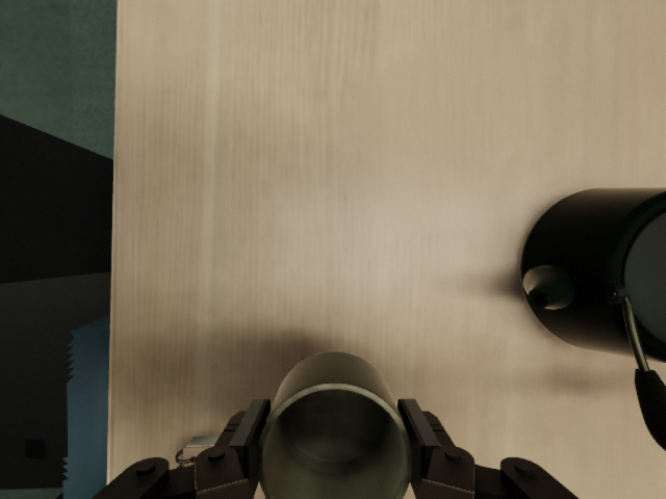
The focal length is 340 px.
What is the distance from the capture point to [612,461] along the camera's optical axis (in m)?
0.21

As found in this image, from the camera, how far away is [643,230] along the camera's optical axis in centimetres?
14.9

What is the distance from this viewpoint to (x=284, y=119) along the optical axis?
0.677 feet

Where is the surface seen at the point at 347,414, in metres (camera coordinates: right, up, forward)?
(0.006, -0.076, 0.158)

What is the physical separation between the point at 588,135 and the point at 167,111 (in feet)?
0.84

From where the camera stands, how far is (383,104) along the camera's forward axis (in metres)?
0.21

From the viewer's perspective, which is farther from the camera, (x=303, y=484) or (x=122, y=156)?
(x=122, y=156)

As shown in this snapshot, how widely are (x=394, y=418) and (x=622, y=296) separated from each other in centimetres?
11.1

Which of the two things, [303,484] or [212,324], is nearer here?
[303,484]

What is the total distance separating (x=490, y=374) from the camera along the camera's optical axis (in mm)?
208

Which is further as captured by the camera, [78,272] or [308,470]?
[78,272]

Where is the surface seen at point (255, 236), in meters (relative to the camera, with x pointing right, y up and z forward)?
(-0.047, 0.008, 0.207)

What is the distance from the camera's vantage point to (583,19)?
0.21m

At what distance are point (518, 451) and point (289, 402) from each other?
0.556 ft

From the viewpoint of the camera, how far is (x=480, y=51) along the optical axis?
207mm

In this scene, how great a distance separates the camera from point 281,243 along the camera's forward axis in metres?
0.21
